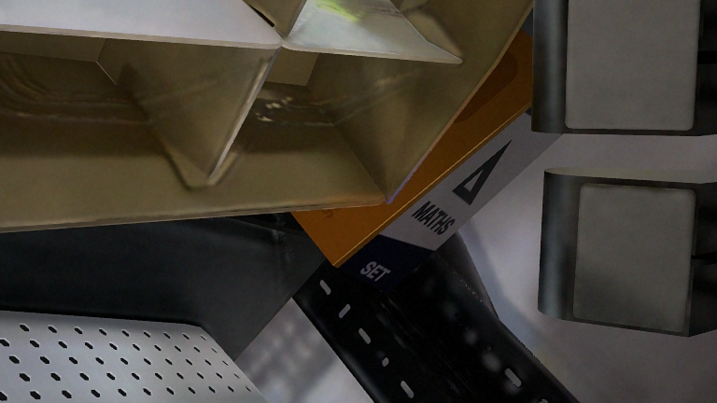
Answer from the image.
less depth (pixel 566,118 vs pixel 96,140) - pixel 566,118
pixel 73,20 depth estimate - 18.5cm
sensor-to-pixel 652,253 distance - 14.1cm
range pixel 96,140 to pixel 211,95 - 4.0cm
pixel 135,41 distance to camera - 26.8cm
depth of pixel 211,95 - 25.3cm
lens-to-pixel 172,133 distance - 26.7cm
